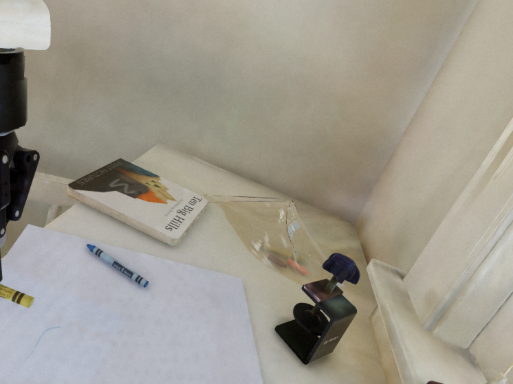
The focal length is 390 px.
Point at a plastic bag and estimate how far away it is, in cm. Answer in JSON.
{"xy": [287, 238], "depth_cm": 56.8}
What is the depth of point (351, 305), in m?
0.423
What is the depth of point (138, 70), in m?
0.849
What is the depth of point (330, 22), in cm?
73.8
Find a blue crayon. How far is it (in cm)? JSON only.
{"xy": [139, 280], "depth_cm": 43.8}
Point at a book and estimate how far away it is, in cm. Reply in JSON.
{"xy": [156, 194], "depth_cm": 62.2}
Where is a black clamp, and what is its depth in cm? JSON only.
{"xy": [301, 341], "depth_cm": 44.2}
